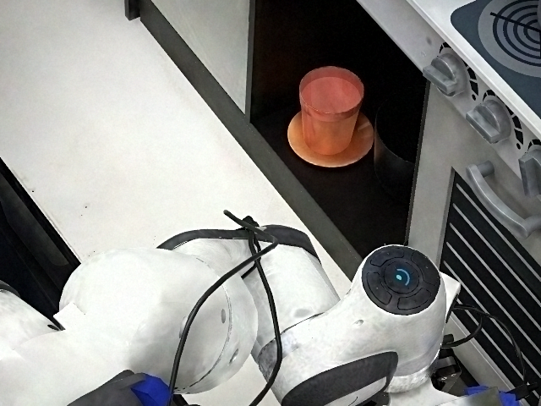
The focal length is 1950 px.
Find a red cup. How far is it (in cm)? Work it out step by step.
Pixel: (323, 131)
Edge pixels: (331, 65), (331, 154)
Span in pixels = 154 − 65 = 89 px
Real span ≈ 10.4 cm
Distance = focal length × real span ÷ span in pixels = 1950 × 10.4 ÷ 89 = 227.9 cm
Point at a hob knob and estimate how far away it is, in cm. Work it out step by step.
Pixel: (494, 133)
Edge pixels: (476, 105), (508, 137)
Span in pixels = √((508 − 476)² + (137 − 105)²) = 45 px
Real span ≈ 4.2 cm
Distance = focal length × real span ÷ span in pixels = 1950 × 4.2 ÷ 45 = 182.0 cm
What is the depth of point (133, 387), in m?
1.390
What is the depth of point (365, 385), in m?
1.713
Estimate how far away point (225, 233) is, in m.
1.668
